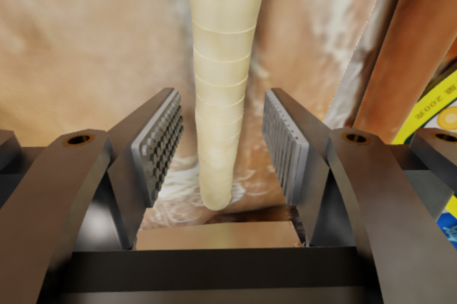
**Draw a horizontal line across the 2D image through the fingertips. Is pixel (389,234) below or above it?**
below

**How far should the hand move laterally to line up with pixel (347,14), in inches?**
2.2 in right

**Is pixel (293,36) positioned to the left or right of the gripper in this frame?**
right

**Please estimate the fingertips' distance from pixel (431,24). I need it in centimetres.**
around 10.3 cm

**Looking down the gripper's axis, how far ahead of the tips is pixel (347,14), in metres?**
around 0.010 m

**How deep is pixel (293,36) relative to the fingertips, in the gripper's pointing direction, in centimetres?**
around 1.2 cm

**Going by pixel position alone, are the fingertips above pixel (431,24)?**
no

